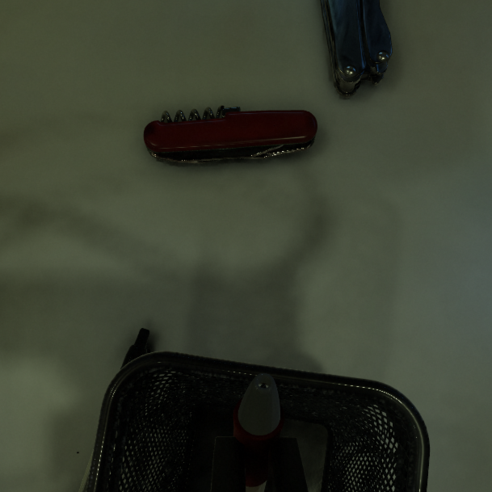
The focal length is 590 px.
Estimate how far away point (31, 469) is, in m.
0.297
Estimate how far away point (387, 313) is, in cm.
30.2
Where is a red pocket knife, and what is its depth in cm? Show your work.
Pixel: (248, 132)
Edge pixels: (143, 139), (317, 126)
Size in pixels = √((317 − 143)² + (139 − 126)²) = 174 px
True size ≈ 9.0 cm
Depth = focal length × true size ÷ size in pixels = 590 × 9.0 ÷ 174 = 30.5 cm
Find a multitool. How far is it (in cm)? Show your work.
Pixel: (364, 23)
Edge pixels: (328, 46), (390, 36)
Size in pixels = √((390 − 328)² + (46 − 36)²) = 63 px
True size ≈ 3.3 cm
Depth = focal length × true size ÷ size in pixels = 590 × 3.3 ÷ 63 = 30.9 cm
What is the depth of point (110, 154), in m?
0.323
